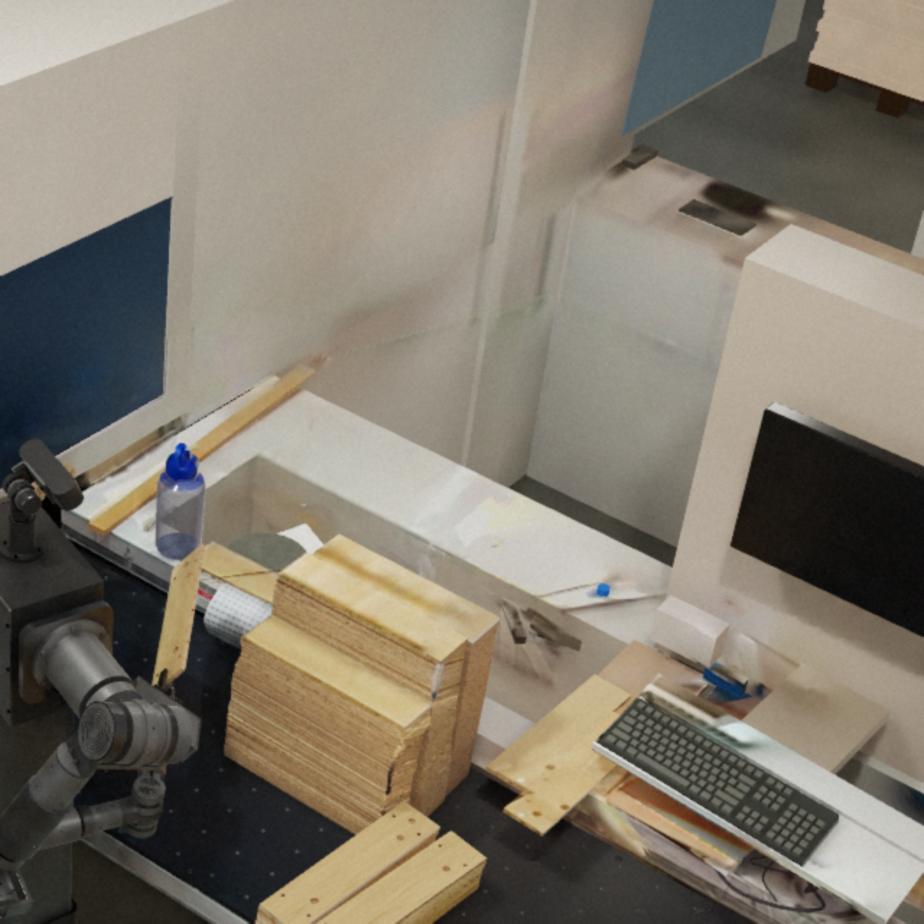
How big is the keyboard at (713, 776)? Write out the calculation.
Real span ≈ 44.6 cm
Edges: (618, 719), (822, 842)
Apparent span = sqrt((822 - 618)^2 + (842 - 719)^2) = 238 px
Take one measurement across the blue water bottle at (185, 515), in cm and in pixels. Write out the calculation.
Real span ≈ 10.0 cm
Edges: (155, 514), (203, 516)
Apparent span = sqrt((203 - 155)^2 + (516 - 514)^2) = 48 px
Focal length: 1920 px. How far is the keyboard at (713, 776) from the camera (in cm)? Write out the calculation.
Distance = focal length * real span / apparent span = 1920 * 44.6 / 238 = 359.8 cm
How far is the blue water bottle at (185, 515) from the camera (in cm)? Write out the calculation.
Distance = focal length * real span / apparent span = 1920 * 10.0 / 48 = 400.0 cm
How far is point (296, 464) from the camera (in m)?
4.505
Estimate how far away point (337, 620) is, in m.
3.632
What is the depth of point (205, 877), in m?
3.553
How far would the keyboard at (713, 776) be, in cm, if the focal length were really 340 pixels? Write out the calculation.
Distance = focal length * real span / apparent span = 340 * 44.6 / 238 = 63.7 cm
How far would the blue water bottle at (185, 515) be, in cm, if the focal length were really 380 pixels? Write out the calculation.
Distance = focal length * real span / apparent span = 380 * 10.0 / 48 = 79.2 cm
